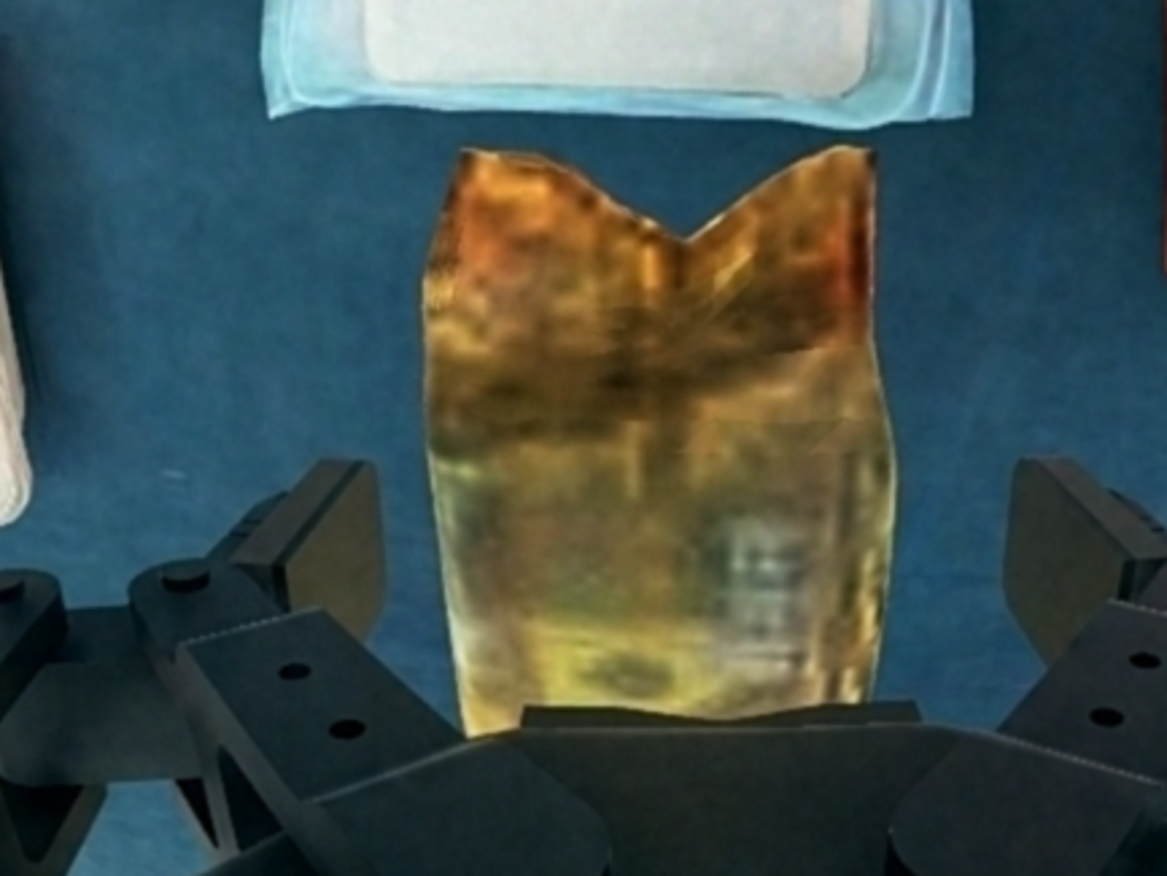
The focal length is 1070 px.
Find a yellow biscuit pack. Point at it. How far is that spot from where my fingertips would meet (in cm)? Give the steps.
Where the fingertips would meet: pixel (696, 515), depth ~ 14.5 cm
Yellow biscuit pack: pixel (675, 478), depth ~ 11.7 cm
Ahead = object depth - fingertip depth = 11.7 - 14.5 = -2.8 cm
Right of the fingertips ~ -0.3 cm
Down from the fingertips ~ -1.0 cm
Total distance = sqrt(ahead**2 + right**2 + down**2) = sqrt((-2.8)**2 + (-0.3)**2 + (-1.0)**2) = 3.0 cm
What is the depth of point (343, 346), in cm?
36.2
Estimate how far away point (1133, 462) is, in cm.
39.0
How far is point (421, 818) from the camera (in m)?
0.051
